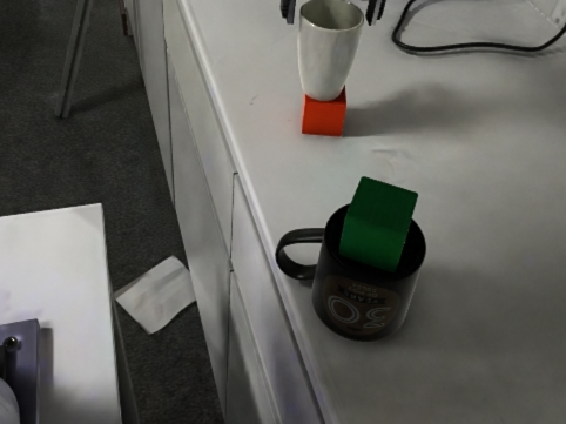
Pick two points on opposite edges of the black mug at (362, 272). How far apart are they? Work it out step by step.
Real size ≈ 12.6 cm
Edge pixels: (277, 245), (414, 289)
Apparent size = √((414 − 277)² + (289 − 245)²) = 144 px
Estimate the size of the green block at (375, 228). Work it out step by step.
Real size ≈ 6.8 cm
Edge pixels: (364, 263), (389, 184)
Apparent size = √((389 − 364)² + (263 − 184)²) = 83 px
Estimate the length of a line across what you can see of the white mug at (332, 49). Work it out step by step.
Real size ≈ 6.5 cm
Edge pixels: (298, 49), (357, 49)
Apparent size = 357 − 298 = 59 px
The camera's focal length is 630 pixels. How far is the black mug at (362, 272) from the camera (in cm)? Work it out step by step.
Depth = focal length × real size ÷ apparent size = 630 × 12.6 ÷ 144 = 55.1 cm
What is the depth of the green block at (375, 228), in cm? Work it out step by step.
Depth = focal length × real size ÷ apparent size = 630 × 6.8 ÷ 83 = 51.6 cm
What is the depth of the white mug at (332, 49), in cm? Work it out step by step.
Depth = focal length × real size ÷ apparent size = 630 × 6.5 ÷ 59 = 69.4 cm
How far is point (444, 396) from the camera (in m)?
0.526
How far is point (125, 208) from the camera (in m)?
1.815
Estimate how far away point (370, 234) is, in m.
0.494
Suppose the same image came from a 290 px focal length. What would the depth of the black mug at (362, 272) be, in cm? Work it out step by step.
Depth = focal length × real size ÷ apparent size = 290 × 12.6 ÷ 144 = 25.4 cm
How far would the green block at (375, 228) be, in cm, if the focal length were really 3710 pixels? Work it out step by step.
Depth = focal length × real size ÷ apparent size = 3710 × 6.8 ÷ 83 = 304.0 cm
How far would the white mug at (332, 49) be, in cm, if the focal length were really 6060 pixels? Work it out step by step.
Depth = focal length × real size ÷ apparent size = 6060 × 6.5 ÷ 59 = 667.6 cm
